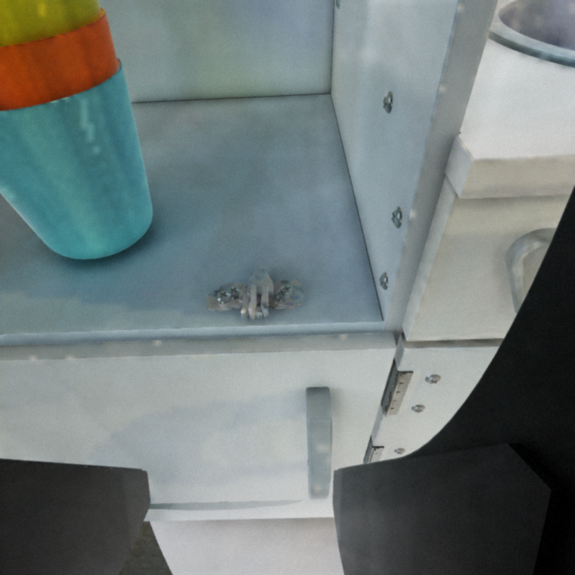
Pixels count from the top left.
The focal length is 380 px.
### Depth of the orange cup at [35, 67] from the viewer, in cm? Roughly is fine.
Estimated at 13 cm.

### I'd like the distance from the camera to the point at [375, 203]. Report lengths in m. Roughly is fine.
Looks like 0.18 m.

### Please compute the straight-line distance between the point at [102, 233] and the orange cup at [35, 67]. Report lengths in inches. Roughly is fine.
roughly 3 in

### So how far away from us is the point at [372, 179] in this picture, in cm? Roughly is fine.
18 cm, roughly.

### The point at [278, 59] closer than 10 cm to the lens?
nope

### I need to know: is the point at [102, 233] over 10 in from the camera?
nope

